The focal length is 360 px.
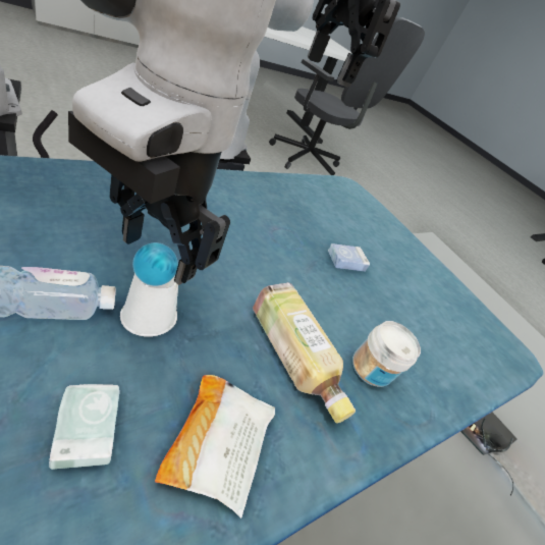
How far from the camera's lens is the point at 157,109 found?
9.74 inches

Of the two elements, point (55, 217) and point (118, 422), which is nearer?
point (118, 422)

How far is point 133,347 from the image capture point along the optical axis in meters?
0.45

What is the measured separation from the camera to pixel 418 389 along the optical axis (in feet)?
1.89

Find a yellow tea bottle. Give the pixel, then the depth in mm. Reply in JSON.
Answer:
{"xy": [320, 369], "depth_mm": 456}

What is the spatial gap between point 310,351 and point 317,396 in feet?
0.25

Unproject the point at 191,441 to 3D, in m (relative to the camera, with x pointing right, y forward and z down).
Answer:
(-0.086, 0.373, 0.178)

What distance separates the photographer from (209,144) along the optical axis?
0.29 meters

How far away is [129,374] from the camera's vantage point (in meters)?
0.42

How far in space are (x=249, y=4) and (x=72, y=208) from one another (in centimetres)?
48.1

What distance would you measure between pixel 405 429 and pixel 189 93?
0.50 meters

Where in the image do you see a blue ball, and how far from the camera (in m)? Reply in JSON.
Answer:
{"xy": [162, 261], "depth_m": 0.402}

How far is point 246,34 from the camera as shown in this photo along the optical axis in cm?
24.0

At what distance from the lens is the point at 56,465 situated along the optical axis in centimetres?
32.7

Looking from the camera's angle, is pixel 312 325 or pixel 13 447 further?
pixel 312 325

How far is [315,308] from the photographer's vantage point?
623mm

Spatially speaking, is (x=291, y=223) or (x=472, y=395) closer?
(x=472, y=395)

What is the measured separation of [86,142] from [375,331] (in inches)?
16.84

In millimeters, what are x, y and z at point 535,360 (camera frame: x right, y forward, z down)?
(543, 752, 181)
